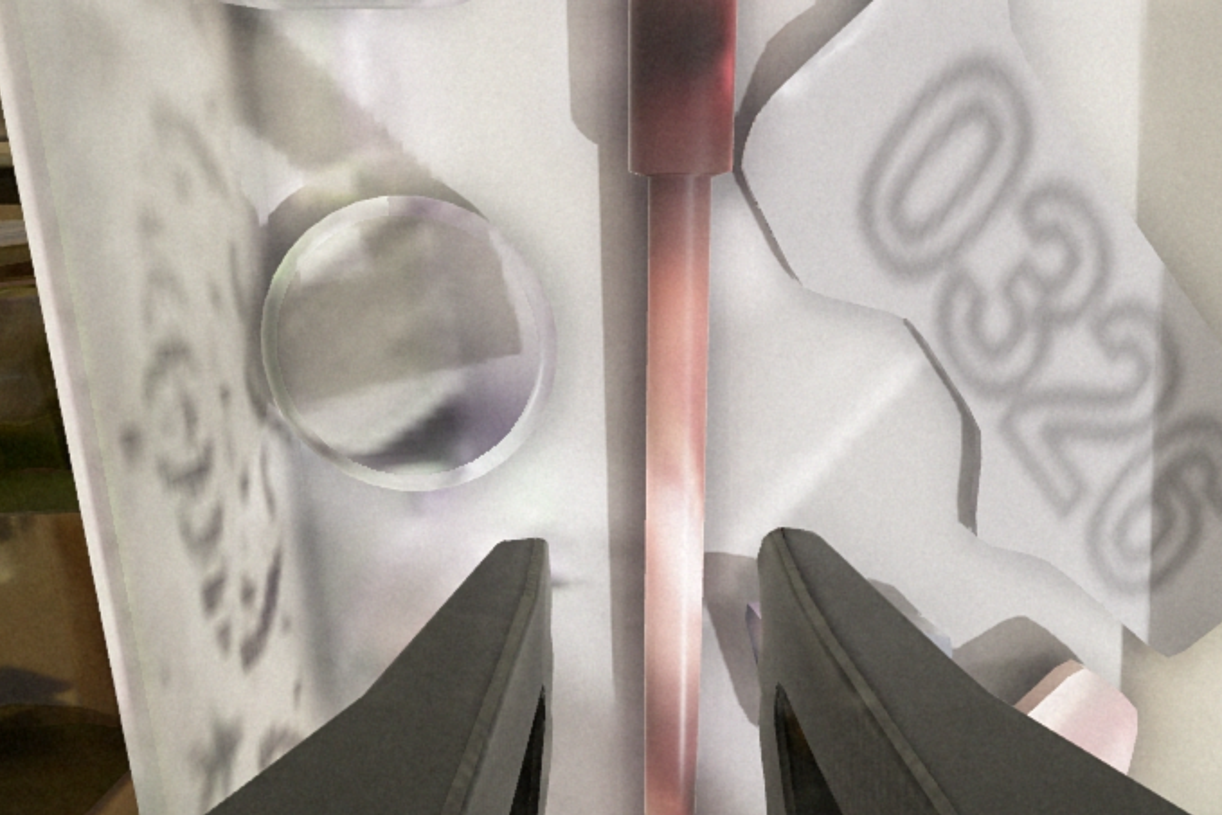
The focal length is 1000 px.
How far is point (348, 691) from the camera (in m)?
0.149
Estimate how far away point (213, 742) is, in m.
0.114
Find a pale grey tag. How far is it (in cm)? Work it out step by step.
Position in the image: (1140, 472)
Edges: (835, 34), (1211, 630)
Span in the image = sqrt((1211 - 835)^2 + (630 - 34)^2) = 705 px
True span: about 9.8 cm
Depth = focal length * true span / span in the image = 1000 * 9.8 / 705 = 13.9 cm
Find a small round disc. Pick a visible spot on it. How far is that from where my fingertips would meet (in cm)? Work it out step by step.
Where the fingertips would meet: pixel (654, 579), depth: about 9.9 cm
Small round disc: pixel (391, 366), depth: about 13.1 cm
Forward = object depth - fingertip depth = 13.1 - 9.9 = 3.2 cm
Right of the fingertips: about -3.3 cm
Down from the fingertips: about -2.3 cm
Total distance = sqrt(forward^2 + right^2 + down^2) = sqrt(3.2^2 + (-3.3)^2 + (-2.3)^2) = 5.1 cm
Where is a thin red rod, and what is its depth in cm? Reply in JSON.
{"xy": [661, 62], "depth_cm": 11.7}
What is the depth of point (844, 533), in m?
0.142
